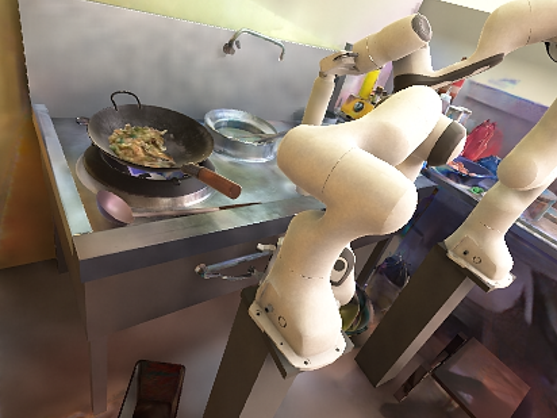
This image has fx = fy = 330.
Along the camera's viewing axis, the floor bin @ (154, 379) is one hundred eleven centimetres out.
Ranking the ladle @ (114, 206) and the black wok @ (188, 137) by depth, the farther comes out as the black wok.
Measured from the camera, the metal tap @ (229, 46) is one hundred thirty-three centimetres away.
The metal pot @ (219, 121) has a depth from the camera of one hundred forty-two centimetres.
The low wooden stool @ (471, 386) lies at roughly one hundred twenty-nine centimetres from the camera.
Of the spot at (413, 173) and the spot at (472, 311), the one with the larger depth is the spot at (472, 311).
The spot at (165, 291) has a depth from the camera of eighty-nine centimetres.
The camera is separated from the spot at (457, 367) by one hundred thirty-five centimetres.
